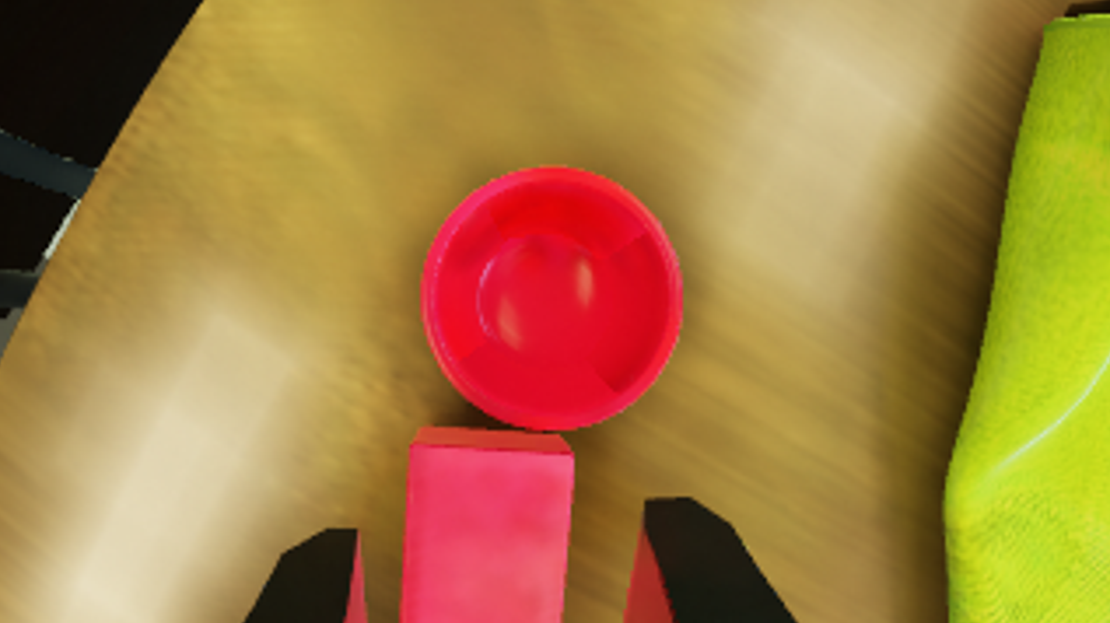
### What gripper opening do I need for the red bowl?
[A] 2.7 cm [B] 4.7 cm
B

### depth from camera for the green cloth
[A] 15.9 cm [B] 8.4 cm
A

